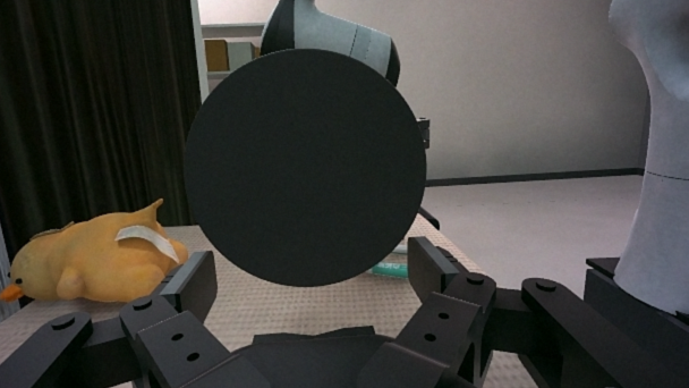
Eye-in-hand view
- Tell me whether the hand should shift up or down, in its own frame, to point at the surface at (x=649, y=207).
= down
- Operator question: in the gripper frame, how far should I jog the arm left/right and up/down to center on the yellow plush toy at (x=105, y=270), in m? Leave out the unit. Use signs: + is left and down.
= (0.232, 0.109)
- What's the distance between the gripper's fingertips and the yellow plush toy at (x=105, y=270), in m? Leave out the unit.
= 0.336
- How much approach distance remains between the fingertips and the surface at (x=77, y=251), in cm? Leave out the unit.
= 22.3
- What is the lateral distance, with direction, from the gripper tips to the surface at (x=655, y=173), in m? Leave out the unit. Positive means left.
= -0.382
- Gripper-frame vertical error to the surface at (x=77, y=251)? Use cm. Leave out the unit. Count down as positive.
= 8.7
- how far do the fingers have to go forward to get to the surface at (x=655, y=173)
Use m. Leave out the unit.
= 0.193
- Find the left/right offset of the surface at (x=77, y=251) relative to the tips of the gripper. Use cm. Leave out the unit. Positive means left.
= 26.4
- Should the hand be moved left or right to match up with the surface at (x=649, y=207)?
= right
